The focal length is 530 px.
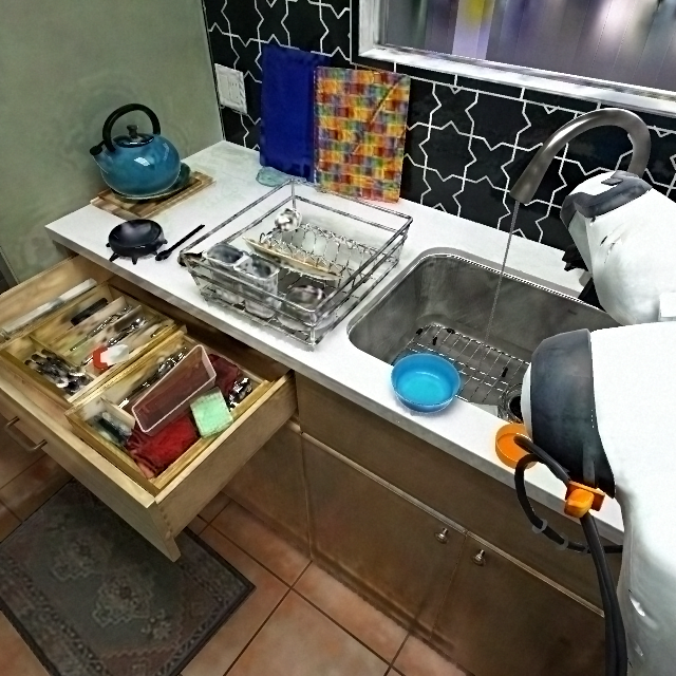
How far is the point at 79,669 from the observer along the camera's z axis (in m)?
1.427

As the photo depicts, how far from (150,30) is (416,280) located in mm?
964

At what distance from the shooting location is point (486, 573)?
1.048 metres

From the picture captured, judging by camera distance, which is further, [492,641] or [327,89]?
[327,89]

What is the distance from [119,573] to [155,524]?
3.064ft

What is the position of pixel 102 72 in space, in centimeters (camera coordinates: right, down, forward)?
(-59.2, -66.9, 132.4)

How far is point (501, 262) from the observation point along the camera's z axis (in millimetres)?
1213

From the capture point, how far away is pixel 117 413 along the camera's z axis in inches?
43.84

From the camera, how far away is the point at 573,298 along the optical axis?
45.22 inches

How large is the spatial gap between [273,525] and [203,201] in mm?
1002

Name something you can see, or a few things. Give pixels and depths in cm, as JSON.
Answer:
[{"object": "blue kettle", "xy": [161, 172], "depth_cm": 133.7}, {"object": "silver dish rack", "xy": [332, 327], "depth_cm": 101.8}, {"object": "blue bowl", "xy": [419, 390], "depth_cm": 92.9}, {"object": "colourful checkered board", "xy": [371, 135], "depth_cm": 132.8}, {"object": "cabinet door", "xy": [415, 543], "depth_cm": 115.2}, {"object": "sink bottom grid", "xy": [417, 333], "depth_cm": 136.0}]

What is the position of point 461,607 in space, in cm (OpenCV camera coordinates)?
(28.1, 61.6, 119.9)

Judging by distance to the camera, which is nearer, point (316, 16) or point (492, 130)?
point (492, 130)

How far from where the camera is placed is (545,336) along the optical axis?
1236 millimetres

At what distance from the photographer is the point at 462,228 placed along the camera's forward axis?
1.321m

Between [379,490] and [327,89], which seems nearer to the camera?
[379,490]

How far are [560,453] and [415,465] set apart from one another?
0.670 m

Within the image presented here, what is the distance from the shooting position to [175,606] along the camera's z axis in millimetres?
1541
